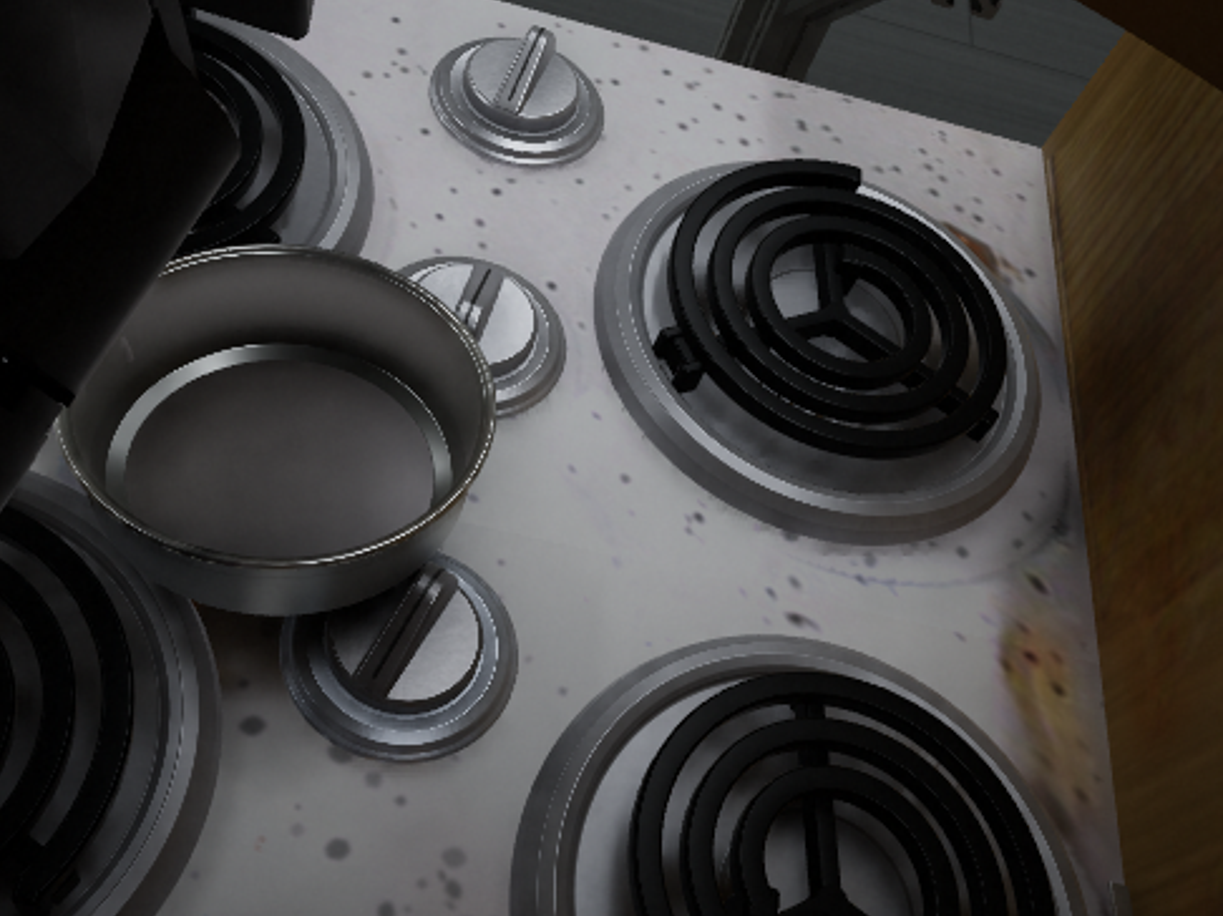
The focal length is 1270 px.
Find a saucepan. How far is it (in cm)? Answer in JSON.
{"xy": [295, 411], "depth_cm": 32.3}
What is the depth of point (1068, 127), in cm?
43.7
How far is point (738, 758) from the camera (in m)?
0.287
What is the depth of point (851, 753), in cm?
29.8
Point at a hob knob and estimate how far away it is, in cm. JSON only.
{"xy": [386, 642], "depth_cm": 28.7}
